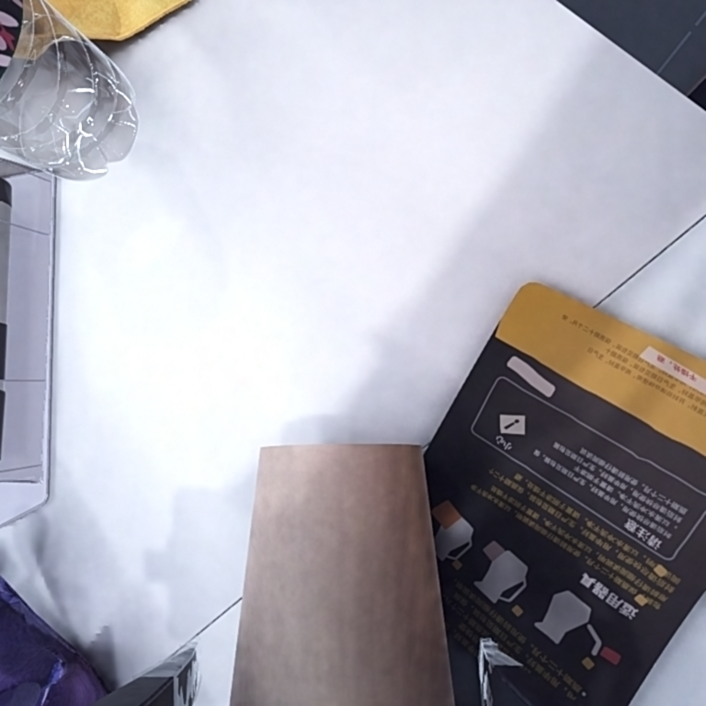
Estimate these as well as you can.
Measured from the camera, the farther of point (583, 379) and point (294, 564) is point (583, 379).
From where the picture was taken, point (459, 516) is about 0.148 meters away.
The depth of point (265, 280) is 0.181 meters.
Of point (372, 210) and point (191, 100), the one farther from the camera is point (191, 100).
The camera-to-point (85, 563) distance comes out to 0.195 meters.
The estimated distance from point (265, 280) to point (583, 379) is 0.130 meters.
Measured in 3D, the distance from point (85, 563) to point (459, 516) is 0.176 meters.
